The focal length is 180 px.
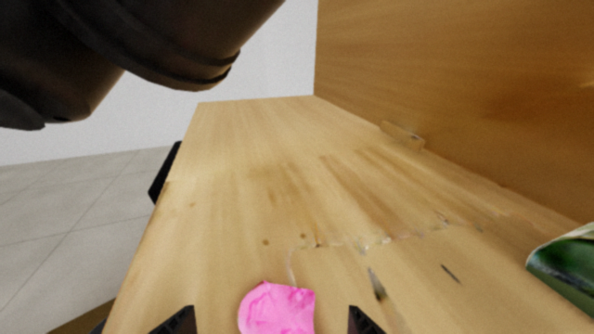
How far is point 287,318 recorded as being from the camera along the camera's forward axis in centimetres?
12.4

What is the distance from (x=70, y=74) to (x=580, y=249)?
0.354 m

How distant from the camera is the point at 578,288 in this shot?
136mm

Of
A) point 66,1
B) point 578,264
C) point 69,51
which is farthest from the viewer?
point 578,264

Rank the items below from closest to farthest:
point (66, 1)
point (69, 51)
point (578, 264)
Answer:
point (66, 1) < point (69, 51) < point (578, 264)

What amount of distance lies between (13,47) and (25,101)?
0.034m

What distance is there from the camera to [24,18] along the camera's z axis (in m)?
0.075

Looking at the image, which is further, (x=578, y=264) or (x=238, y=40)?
(x=578, y=264)

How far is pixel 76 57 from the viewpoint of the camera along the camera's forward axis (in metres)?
0.090

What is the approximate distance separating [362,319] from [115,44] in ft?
0.547

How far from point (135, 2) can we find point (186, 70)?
0.090 feet

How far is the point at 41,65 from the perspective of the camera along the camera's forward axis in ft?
0.257

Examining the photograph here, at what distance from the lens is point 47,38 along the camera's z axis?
80 millimetres

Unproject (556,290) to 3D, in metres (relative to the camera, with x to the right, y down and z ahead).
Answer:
(0.217, 0.104, 0.148)

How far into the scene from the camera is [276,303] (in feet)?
0.435

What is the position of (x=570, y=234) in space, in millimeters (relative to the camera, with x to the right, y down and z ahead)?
(224, 55, 145)

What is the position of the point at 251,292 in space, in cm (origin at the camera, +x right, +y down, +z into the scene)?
(-3.5, 9.7, 13.7)

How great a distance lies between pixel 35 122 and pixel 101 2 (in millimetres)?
83

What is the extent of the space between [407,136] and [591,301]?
0.290 metres

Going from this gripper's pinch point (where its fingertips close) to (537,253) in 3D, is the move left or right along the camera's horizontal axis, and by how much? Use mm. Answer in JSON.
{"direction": "right", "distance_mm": 222}

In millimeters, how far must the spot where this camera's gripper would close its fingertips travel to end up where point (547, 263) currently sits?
227

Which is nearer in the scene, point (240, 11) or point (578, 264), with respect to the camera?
point (240, 11)

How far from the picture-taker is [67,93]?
9.0cm

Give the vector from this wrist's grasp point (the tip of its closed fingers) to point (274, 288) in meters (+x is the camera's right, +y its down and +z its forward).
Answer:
(-0.004, 0.009, 0.026)

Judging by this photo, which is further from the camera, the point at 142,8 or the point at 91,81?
the point at 91,81

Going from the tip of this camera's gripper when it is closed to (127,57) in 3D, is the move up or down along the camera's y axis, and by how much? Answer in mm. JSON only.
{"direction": "up", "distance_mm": 133}

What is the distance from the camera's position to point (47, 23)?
0.080m
